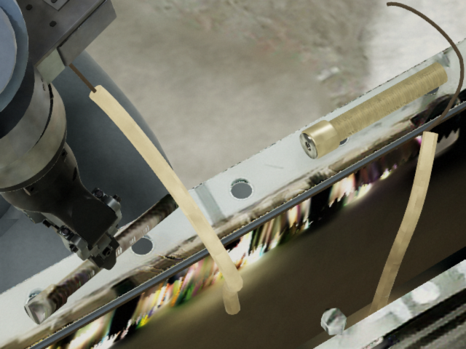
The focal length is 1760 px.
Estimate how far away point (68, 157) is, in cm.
102.4
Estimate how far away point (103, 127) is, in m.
1.750
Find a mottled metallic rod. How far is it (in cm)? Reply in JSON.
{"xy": [52, 294], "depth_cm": 113.7}
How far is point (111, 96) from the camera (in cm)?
111.7
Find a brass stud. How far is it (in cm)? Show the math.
Pixel: (413, 89)
Opposite edges: (303, 149), (444, 69)
Apparent size = sqrt((444 - 303)^2 + (149 - 69)^2) = 162 px
Actual size: about 12.1 cm
Depth = focal length * actual size / apparent size = 1760 * 12.1 / 162 = 131.5 cm
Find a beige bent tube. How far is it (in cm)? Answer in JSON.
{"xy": [230, 282], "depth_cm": 118.1}
